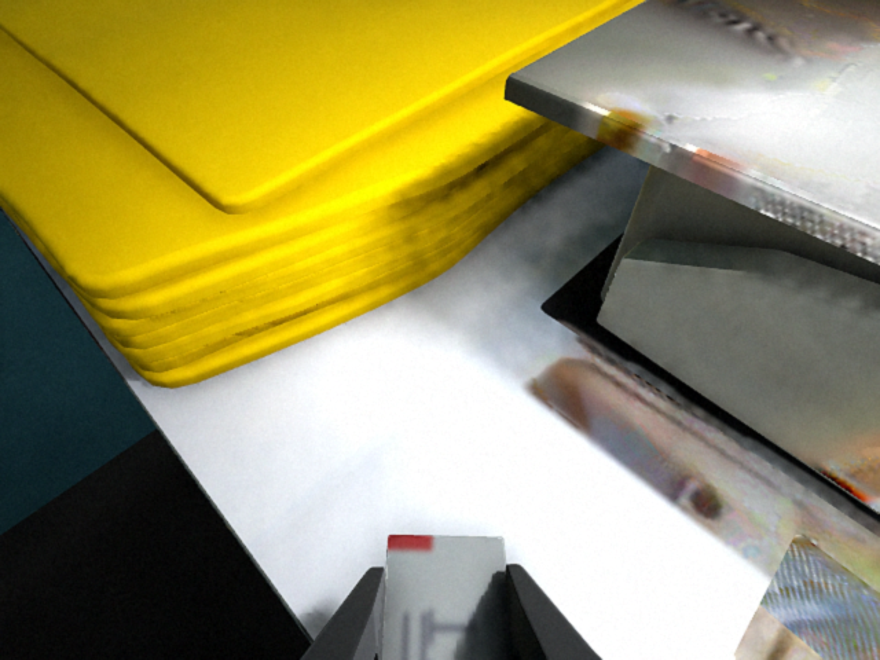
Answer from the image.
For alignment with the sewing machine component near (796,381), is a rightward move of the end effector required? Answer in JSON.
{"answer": true}
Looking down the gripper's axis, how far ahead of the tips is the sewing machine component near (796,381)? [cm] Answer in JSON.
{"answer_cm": 3.0}
